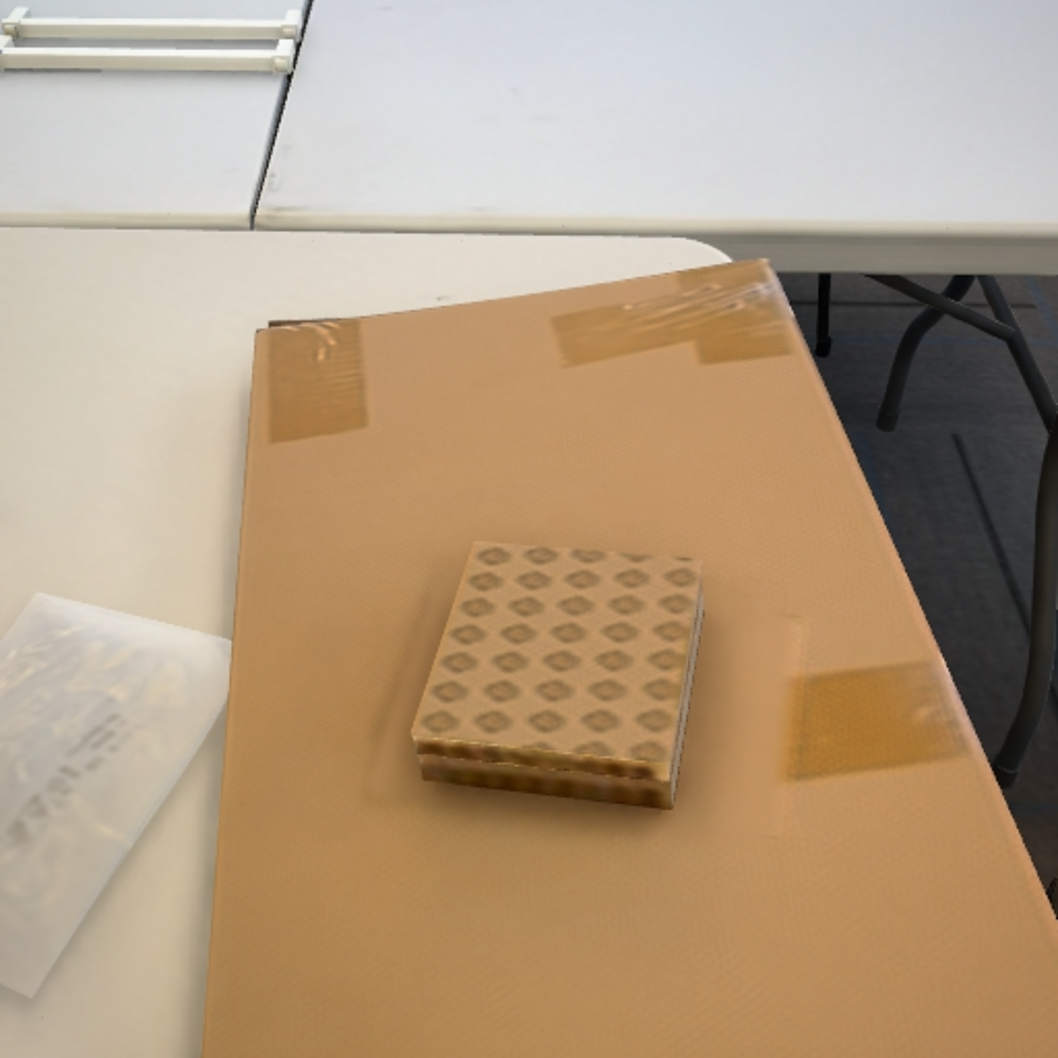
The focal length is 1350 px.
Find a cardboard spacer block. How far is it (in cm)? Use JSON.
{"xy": [482, 778], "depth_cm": 52.9}
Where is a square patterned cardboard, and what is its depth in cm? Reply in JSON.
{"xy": [623, 641], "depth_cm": 53.6}
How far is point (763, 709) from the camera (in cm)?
54.7
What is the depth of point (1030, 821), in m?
1.474
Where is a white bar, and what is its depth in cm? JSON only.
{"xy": [284, 50], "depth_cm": 110.8}
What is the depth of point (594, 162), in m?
1.011
